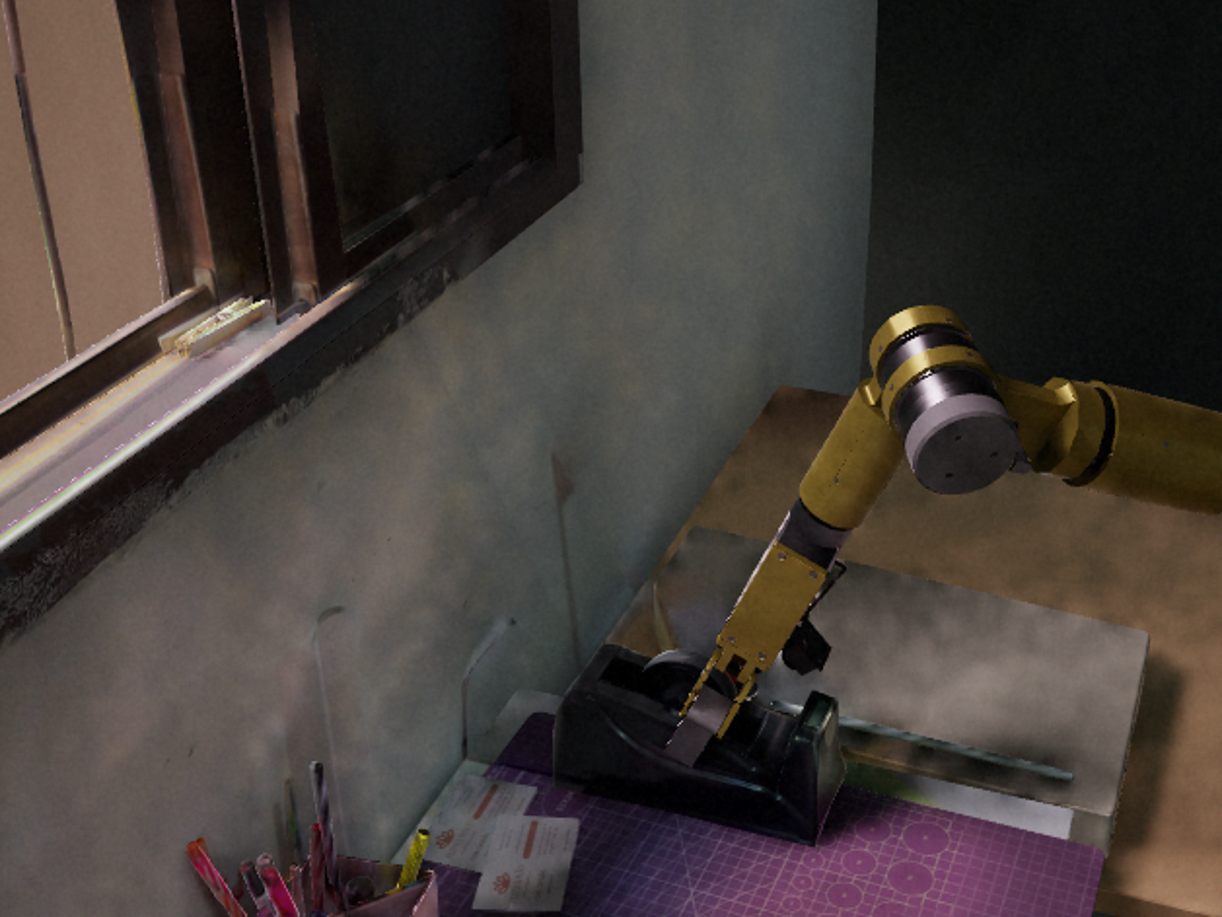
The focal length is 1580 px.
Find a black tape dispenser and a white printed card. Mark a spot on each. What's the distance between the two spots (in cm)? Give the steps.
Black tape dispenser: at (798, 773), depth ≈ 109.8 cm
White printed card: at (536, 877), depth ≈ 108.0 cm
Difference in the image plane ≈ 19.3 cm
Depth difference = 109.8 - 108.0 = 1.8 cm
Total distance = √(difference in the image plane² + depth difference²) = √(19.3² + 1.8²) = 19.4 cm
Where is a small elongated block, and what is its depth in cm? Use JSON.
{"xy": [215, 331], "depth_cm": 94.8}
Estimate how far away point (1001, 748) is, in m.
1.26
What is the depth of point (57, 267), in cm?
99.8
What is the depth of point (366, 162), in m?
1.00
